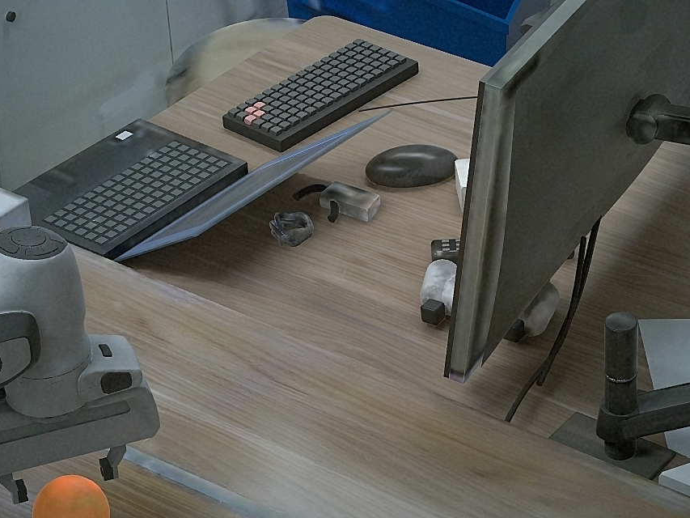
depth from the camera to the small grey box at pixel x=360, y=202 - 10 ft
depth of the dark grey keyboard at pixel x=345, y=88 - 10 ft
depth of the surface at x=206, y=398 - 8 ft
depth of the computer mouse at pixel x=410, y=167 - 10 ft
